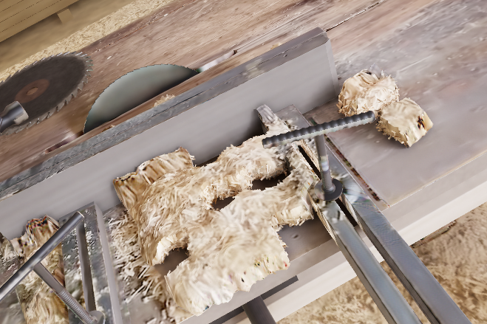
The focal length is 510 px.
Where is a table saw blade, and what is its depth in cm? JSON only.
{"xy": [122, 88], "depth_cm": 85.9}
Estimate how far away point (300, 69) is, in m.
0.673
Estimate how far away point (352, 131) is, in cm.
66.0
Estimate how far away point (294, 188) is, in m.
0.583
